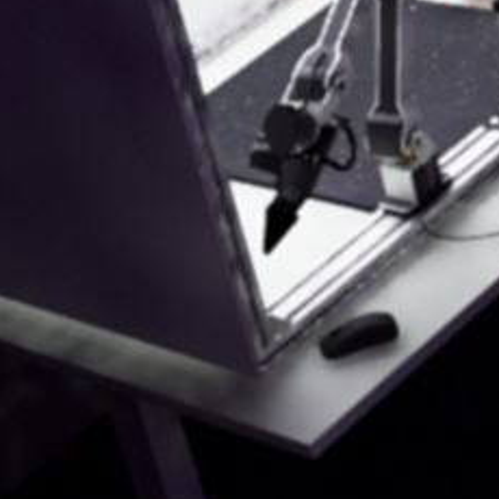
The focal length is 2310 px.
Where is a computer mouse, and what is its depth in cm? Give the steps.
Position in the image: (365, 335)
Edge pixels: (319, 346), (396, 322)
Size in the image = sqrt((396 - 319)**2 + (346 - 322)**2) = 81 px
Physical size ~ 11.5 cm
Depth = focal length * physical size / size in the image = 2310 * 11.5 / 81 = 328.0 cm
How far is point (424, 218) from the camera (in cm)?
345.3
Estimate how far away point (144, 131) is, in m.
3.136
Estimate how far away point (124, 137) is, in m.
3.177
